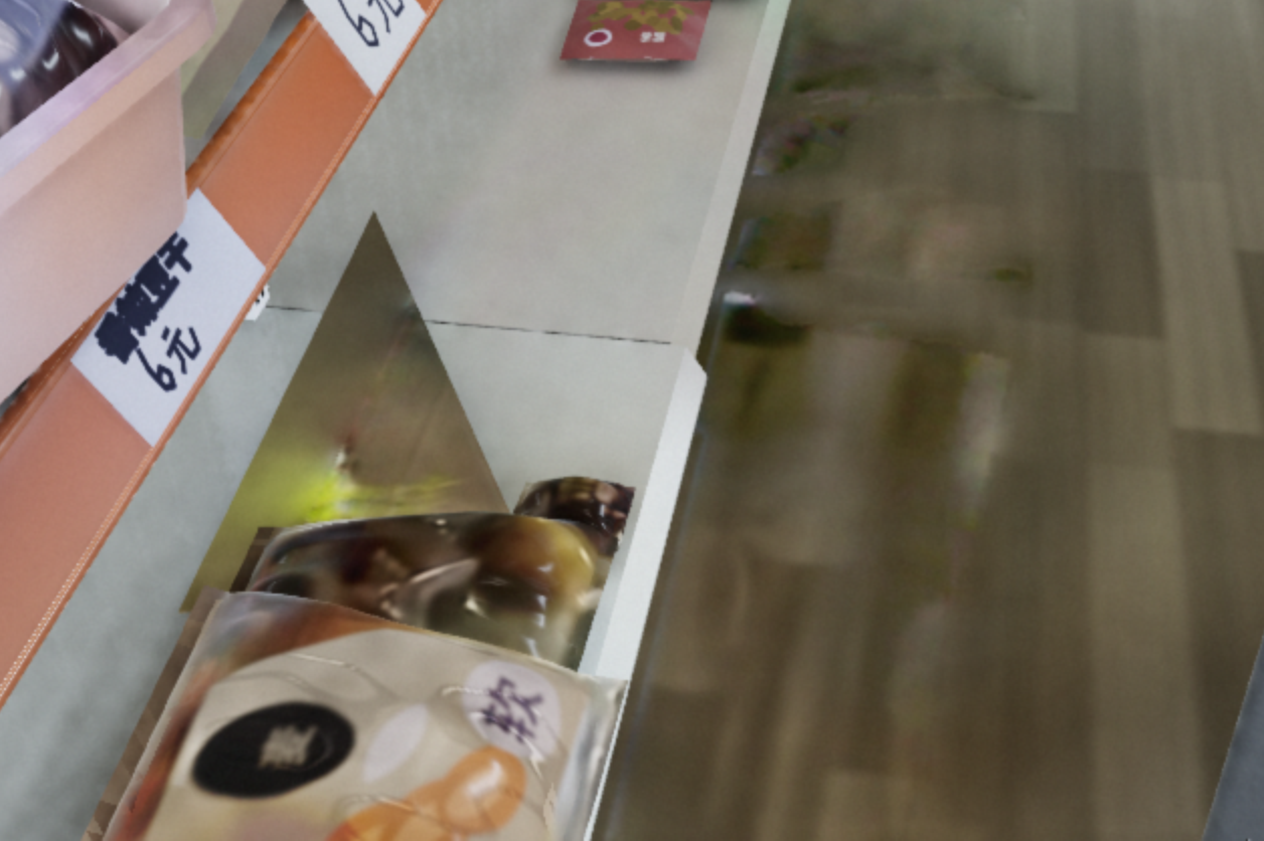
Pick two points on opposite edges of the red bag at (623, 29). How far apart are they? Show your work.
Real span: about 13.3 cm
Edge pixels: (570, 29), (703, 29)
Span in pixels = 703 - 570 = 133 px
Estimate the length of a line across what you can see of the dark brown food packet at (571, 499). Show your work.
Real span: about 7.4 cm
Edge pixels: (523, 487), (627, 513)
Span in pixels = sqrt((627 - 523)^2 + (513 - 487)^2) = 107 px
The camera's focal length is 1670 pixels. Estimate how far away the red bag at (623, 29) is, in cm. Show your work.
Depth = focal length * real span / span in pixels = 1670 * 13.3 / 133 = 167.0 cm
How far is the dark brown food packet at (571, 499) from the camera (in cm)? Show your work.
Depth = focal length * real span / span in pixels = 1670 * 7.4 / 107 = 115.5 cm
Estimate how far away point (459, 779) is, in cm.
83.6
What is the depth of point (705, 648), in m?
1.188
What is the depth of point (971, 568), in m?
1.247
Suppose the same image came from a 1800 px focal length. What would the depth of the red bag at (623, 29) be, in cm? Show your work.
Depth = focal length * real span / span in pixels = 1800 * 13.3 / 133 = 180.0 cm
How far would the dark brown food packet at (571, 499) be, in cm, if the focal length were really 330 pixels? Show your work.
Depth = focal length * real span / span in pixels = 330 * 7.4 / 107 = 22.8 cm
